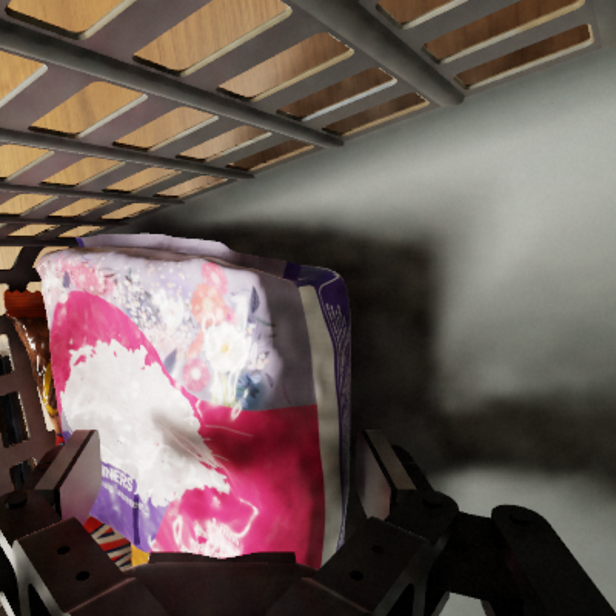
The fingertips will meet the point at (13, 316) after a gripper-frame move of 105 millimetres to the left, 28 millimetres up and 77 millimetres forward.
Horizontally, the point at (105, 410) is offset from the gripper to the left.
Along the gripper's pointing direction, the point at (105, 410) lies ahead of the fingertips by 21 millimetres.
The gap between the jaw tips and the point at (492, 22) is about 165 millimetres.
